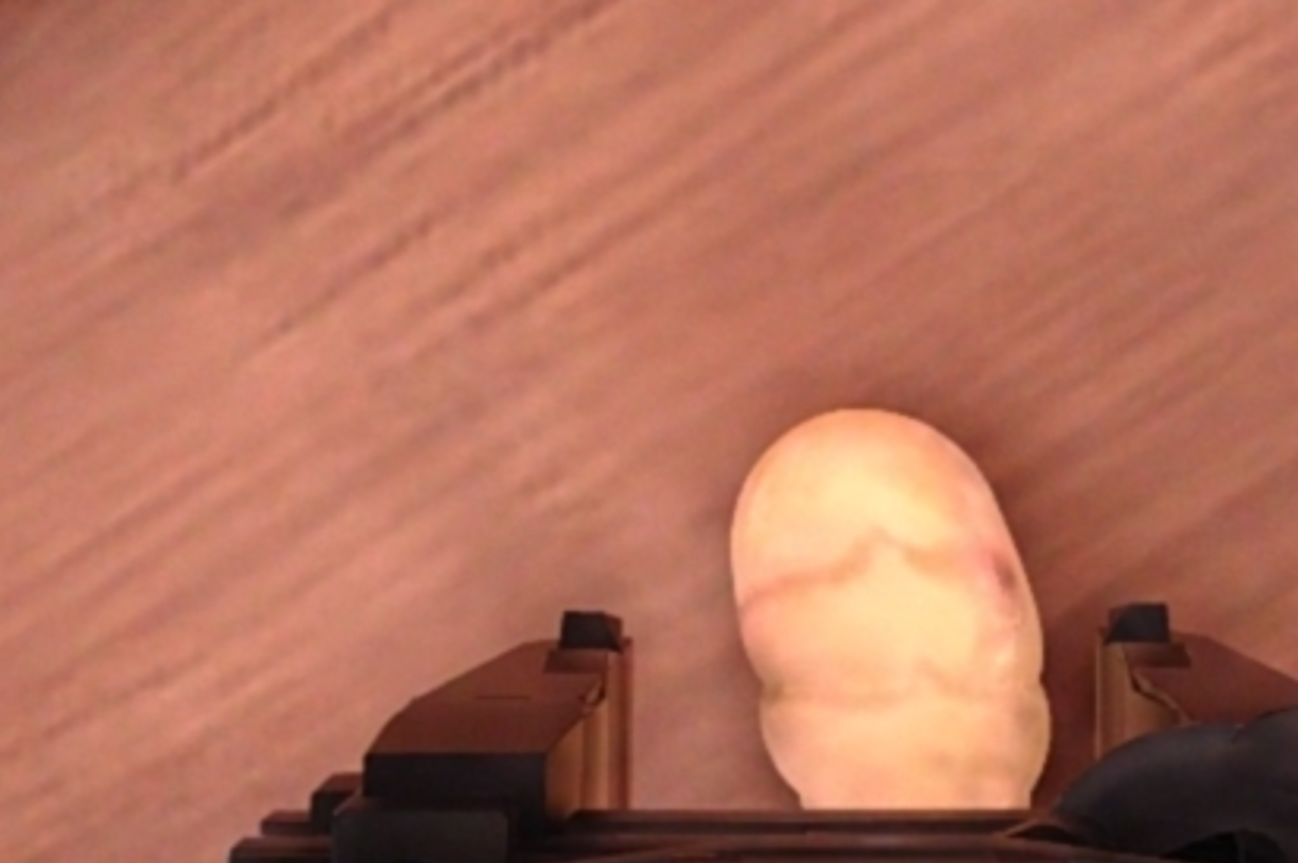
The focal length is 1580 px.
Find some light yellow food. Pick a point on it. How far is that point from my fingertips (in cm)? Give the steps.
Where the fingertips would meet: pixel (864, 743), depth ≈ 17.2 cm
Light yellow food: pixel (883, 537), depth ≈ 16.1 cm
Forward = object depth − fingertip depth = 16.1 − 17.2 = -1.1 cm
Right of the fingertips ≈ 0.2 cm
Down from the fingertips ≈ -2.4 cm
Distance = √(forward² + right² + down²) = √((-1.1)² + 0.2² + (-2.4)²) = 2.6 cm
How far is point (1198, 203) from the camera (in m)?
0.174
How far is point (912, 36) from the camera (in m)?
0.171
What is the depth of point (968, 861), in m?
0.106
